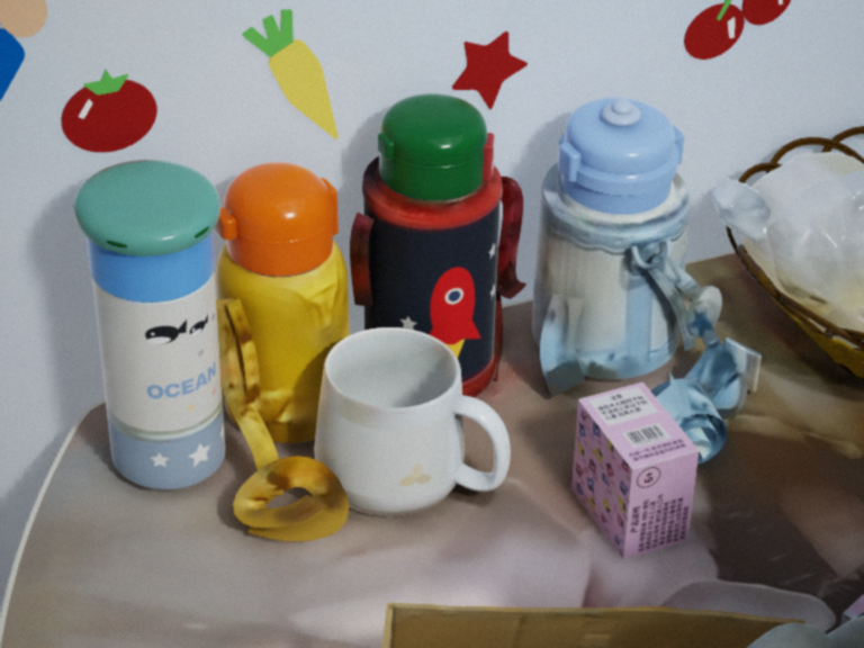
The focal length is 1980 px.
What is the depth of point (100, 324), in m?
1.139
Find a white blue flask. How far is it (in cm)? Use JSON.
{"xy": [159, 367], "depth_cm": 113.5}
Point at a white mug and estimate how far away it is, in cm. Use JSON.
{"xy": [389, 398], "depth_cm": 122.7}
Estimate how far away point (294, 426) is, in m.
1.222
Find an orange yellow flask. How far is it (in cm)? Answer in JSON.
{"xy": [275, 312], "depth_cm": 116.9}
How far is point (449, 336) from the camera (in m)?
1.229
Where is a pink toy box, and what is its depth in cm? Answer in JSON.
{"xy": [618, 488], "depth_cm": 113.7}
